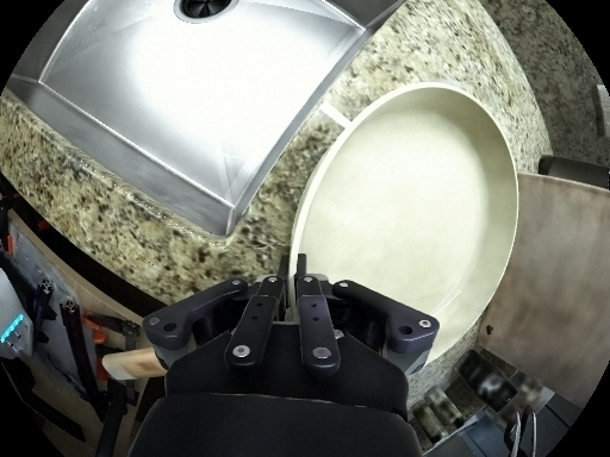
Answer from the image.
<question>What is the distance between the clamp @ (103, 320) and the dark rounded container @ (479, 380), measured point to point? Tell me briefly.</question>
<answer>Close to 0.709 meters.</answer>
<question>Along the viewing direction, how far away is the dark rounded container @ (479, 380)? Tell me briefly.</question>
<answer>Estimated at 0.305 meters.</answer>
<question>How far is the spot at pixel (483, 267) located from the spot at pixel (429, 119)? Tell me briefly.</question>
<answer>roughly 0.208 meters</answer>
